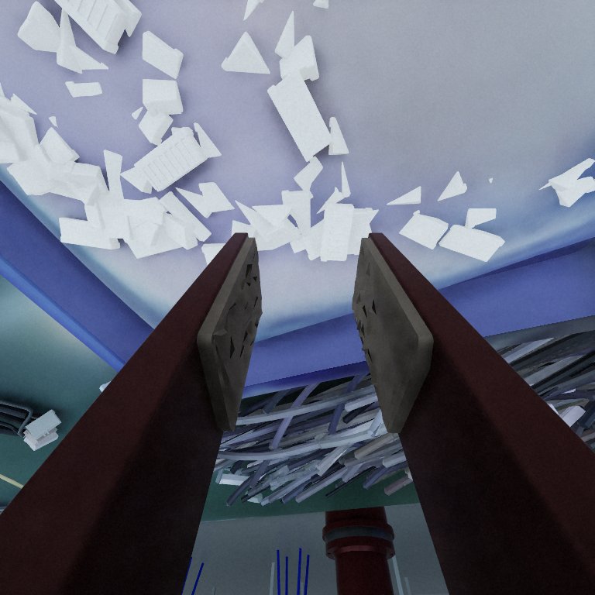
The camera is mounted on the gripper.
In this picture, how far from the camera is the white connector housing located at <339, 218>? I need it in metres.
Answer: Looks like 0.088 metres.
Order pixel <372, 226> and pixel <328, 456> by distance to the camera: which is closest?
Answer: Closer: pixel <372, 226>
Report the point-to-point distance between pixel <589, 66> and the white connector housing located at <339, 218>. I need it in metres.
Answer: ~0.068 metres
